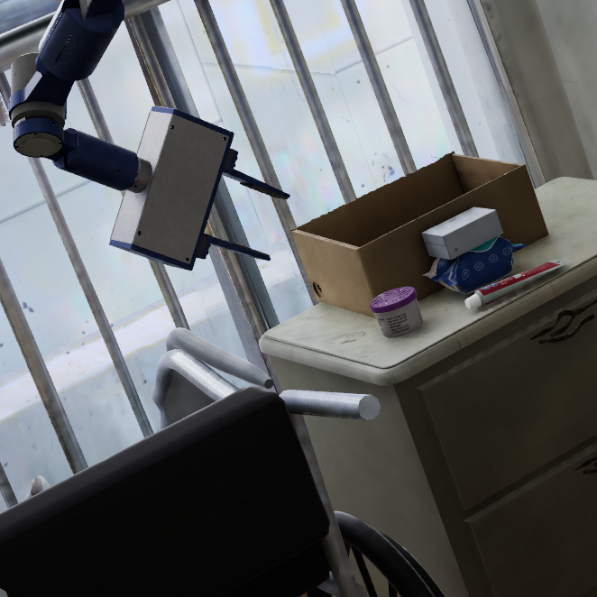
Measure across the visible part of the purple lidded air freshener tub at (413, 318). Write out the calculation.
True size ~ 5.7 cm
Edges: (379, 327), (420, 312)
Size in the image = sqrt((420 - 379)**2 + (327 - 312)**2) = 44 px
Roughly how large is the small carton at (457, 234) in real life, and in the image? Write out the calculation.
True size ~ 10.4 cm
Edges: (427, 250), (497, 215)
Size in the image = sqrt((497 - 427)**2 + (250 - 215)**2) = 78 px
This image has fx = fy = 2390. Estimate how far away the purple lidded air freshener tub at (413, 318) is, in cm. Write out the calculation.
Distance from the camera = focal length * true size / size in the image = 2390 * 5.7 / 44 = 309.6 cm
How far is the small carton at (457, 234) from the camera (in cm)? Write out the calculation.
Distance from the camera = focal length * true size / size in the image = 2390 * 10.4 / 78 = 318.7 cm
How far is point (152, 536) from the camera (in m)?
2.562
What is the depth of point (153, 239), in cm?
248.7
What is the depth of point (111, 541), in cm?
254.0
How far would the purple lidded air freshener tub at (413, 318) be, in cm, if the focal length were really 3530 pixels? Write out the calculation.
Distance from the camera = focal length * true size / size in the image = 3530 * 5.7 / 44 = 457.3 cm
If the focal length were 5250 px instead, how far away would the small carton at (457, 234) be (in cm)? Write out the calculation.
Distance from the camera = focal length * true size / size in the image = 5250 * 10.4 / 78 = 700.0 cm
